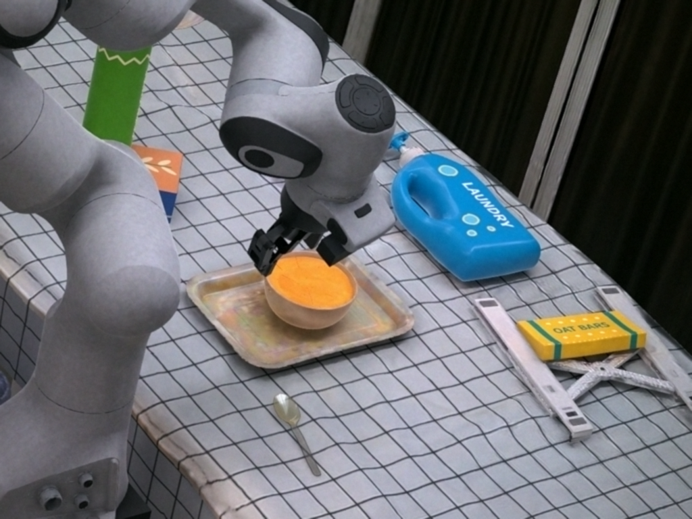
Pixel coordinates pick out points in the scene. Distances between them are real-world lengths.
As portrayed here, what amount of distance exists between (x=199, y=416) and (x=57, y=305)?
39.2 cm

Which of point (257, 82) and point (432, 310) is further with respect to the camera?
point (432, 310)

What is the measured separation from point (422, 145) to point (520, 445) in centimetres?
62.2

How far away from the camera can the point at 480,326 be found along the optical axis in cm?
338.7

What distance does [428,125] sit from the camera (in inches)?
147.85

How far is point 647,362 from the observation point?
11.147 ft

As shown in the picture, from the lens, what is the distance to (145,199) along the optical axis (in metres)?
2.742

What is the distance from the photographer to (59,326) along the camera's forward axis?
2.776 metres

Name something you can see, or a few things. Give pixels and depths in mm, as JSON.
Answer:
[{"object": "white folding stand", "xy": [657, 354], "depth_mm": 3395}, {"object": "blue laundry bottle", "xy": [470, 210], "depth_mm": 3480}, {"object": "spoon", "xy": [288, 415], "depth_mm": 3153}]

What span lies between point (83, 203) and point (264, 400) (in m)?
0.519

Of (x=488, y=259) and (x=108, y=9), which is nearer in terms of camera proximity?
(x=108, y=9)

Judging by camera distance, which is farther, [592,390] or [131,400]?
[592,390]

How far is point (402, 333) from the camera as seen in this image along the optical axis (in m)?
3.306

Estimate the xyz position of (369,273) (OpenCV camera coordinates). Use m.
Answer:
(0.030, 0.017, 3.394)

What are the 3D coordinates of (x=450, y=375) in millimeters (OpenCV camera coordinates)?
(128, 142, 3292)

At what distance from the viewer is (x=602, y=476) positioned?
3200 mm

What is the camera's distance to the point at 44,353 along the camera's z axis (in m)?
2.824

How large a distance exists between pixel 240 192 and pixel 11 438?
2.448ft
